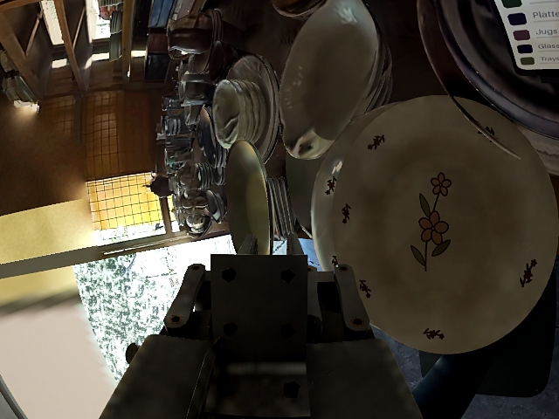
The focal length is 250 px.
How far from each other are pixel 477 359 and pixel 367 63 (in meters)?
0.691

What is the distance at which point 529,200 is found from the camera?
0.308 ft

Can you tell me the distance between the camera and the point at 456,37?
9.8cm

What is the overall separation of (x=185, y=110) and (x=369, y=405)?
0.874m

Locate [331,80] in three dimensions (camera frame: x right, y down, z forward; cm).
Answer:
(5.8, -14.4, 25.0)

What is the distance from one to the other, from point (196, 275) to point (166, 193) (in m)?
1.438

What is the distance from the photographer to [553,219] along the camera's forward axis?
3.07 inches

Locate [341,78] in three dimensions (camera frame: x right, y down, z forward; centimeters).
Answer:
(6.7, -14.0, 23.7)

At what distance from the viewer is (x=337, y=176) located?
0.230 metres

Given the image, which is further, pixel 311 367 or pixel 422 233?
pixel 422 233

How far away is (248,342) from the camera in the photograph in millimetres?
64

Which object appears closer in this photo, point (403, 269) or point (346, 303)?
point (346, 303)

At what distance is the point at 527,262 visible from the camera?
3.73 inches

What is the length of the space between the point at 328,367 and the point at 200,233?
2.979 feet

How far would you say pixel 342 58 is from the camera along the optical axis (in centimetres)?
22.8

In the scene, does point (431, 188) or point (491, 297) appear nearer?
point (491, 297)

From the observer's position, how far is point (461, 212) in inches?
5.71
